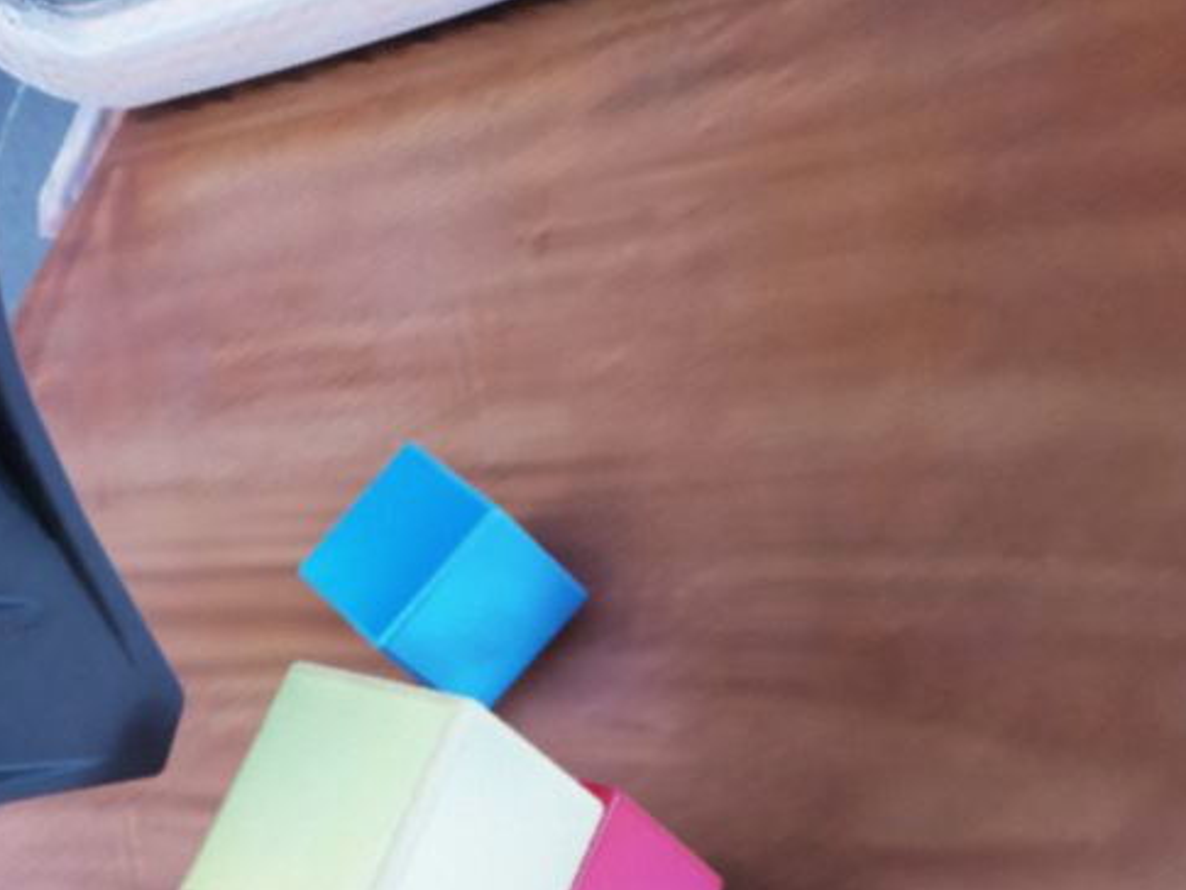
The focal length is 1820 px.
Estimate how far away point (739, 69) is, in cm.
35.0
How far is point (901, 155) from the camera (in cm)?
31.5
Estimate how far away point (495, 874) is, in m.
0.196
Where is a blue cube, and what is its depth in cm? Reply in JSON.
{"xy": [382, 556], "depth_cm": 29.8}
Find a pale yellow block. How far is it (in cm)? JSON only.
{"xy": [390, 830], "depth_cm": 18.6}
